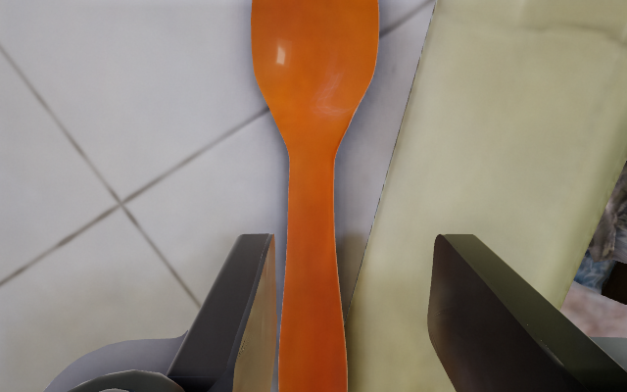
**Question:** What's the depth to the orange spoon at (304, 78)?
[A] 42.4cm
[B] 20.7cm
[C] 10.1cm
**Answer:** [C] 10.1cm

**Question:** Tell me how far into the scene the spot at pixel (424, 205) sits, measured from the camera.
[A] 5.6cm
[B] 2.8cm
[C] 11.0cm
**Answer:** [C] 11.0cm

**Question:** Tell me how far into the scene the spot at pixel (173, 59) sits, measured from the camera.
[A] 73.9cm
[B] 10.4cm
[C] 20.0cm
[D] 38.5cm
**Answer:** [B] 10.4cm

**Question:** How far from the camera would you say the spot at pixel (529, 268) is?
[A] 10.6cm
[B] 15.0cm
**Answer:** [A] 10.6cm

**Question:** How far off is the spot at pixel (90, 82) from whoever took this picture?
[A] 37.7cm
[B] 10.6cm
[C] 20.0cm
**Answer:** [B] 10.6cm

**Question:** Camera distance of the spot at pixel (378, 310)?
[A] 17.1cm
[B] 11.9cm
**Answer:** [B] 11.9cm

